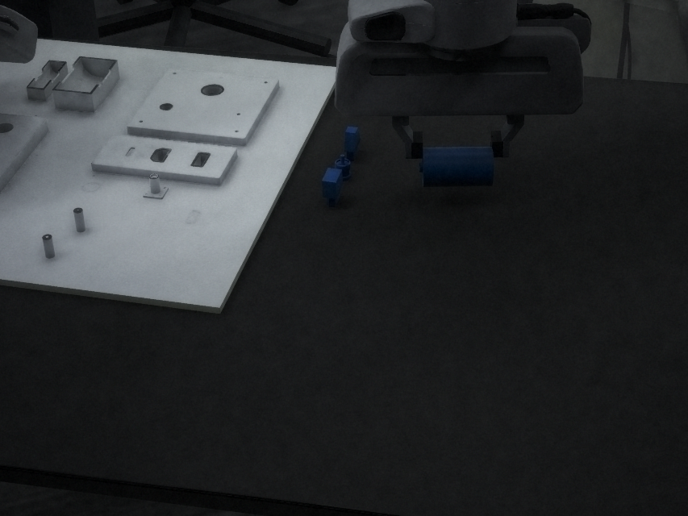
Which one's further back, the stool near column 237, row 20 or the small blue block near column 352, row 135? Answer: the stool
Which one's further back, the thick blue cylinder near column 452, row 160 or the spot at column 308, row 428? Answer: the thick blue cylinder near column 452, row 160
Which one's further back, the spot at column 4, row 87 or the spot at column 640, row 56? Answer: the spot at column 640, row 56
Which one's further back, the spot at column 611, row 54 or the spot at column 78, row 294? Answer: the spot at column 611, row 54
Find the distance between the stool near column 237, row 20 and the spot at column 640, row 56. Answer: roughly 1.04 m
